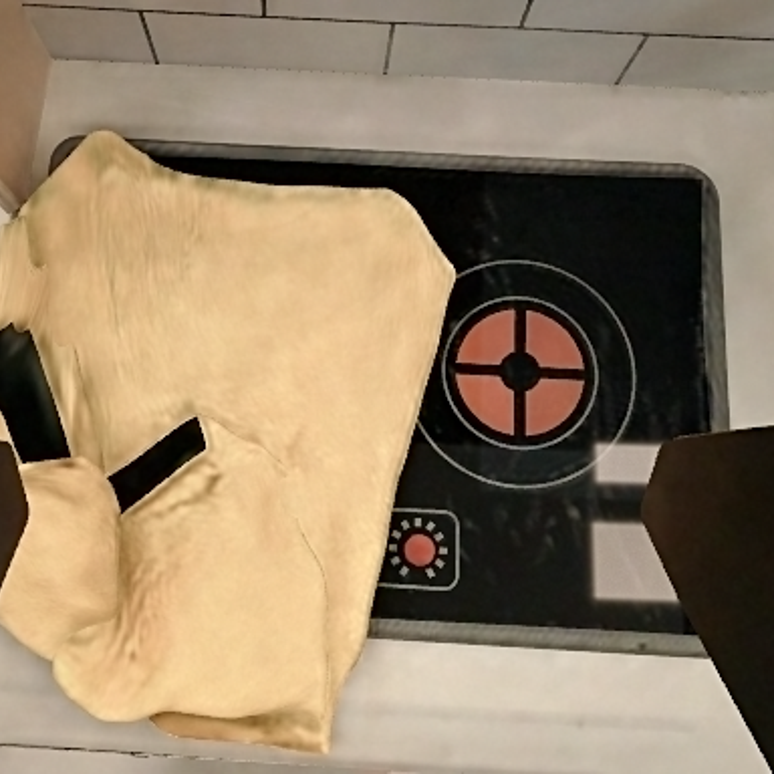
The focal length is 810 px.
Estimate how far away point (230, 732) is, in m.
0.29
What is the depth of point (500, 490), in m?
0.31
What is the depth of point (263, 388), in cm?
31.3
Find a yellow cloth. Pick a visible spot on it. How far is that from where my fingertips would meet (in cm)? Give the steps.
Where the fingertips would meet: pixel (335, 473), depth ≈ 9.5 cm
Yellow cloth: pixel (196, 504), depth ≈ 29.1 cm
Forward = object depth − fingertip depth = 29.1 − 9.5 = 19.6 cm
Right of the fingertips ≈ -4.5 cm
Down from the fingertips ≈ 3.2 cm
Distance = √(forward² + right² + down²) = √(19.6² + (-4.5)² + 3.2²) = 20.4 cm
